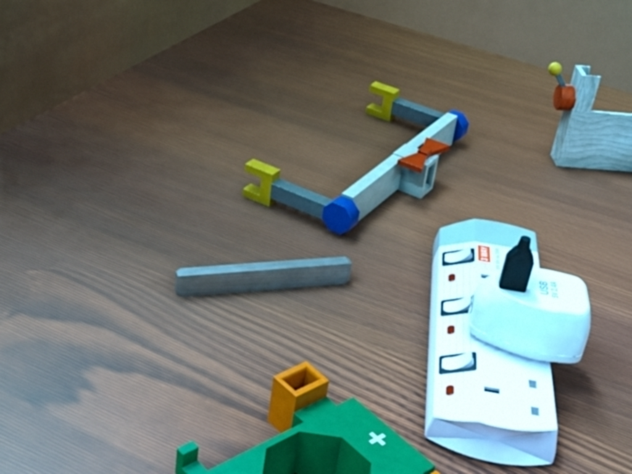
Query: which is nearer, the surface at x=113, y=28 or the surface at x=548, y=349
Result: surface at x=548, y=349
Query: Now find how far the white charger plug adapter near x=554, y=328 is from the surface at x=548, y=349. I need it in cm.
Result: 1.4
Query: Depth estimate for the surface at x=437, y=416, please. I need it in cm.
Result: 55.4
